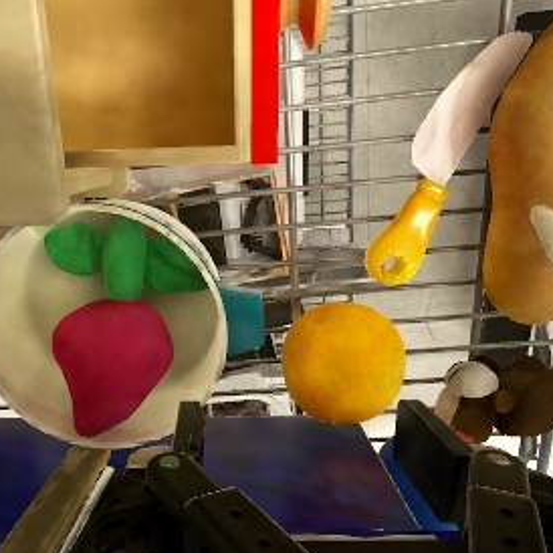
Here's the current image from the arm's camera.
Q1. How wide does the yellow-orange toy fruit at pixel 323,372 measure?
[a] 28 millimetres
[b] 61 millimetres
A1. [b]

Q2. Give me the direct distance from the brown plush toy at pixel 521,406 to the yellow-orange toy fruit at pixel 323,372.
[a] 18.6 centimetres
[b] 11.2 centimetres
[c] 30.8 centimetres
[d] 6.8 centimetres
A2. [b]

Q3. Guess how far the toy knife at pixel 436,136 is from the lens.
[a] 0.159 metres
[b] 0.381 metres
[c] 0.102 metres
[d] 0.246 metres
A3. [d]

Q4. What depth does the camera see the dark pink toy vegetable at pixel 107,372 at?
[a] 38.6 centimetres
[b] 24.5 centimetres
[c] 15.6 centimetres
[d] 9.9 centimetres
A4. [b]

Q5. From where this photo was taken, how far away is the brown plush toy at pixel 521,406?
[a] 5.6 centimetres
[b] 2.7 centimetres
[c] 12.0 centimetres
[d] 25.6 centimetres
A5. [d]

